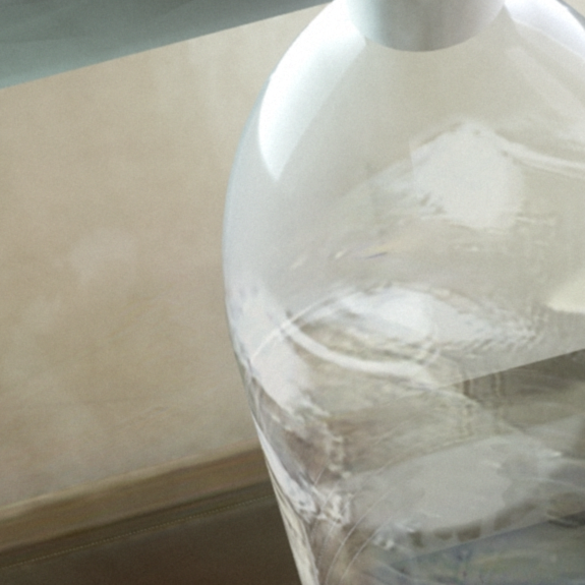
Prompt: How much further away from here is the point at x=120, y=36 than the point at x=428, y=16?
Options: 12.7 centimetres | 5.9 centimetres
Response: 12.7 centimetres

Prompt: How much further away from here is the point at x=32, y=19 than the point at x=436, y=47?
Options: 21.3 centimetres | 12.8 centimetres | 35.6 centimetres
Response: 12.8 centimetres

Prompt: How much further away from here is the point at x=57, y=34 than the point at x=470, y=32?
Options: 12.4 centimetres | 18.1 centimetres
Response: 12.4 centimetres

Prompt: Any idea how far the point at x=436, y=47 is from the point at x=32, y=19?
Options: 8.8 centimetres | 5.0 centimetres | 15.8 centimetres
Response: 15.8 centimetres

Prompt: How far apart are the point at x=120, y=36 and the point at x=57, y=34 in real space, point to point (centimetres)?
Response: 1.6 centimetres

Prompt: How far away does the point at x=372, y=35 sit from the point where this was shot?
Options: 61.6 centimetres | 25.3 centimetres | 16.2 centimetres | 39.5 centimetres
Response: 39.5 centimetres

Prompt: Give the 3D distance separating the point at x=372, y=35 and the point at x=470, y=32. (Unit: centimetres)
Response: 1.8 centimetres

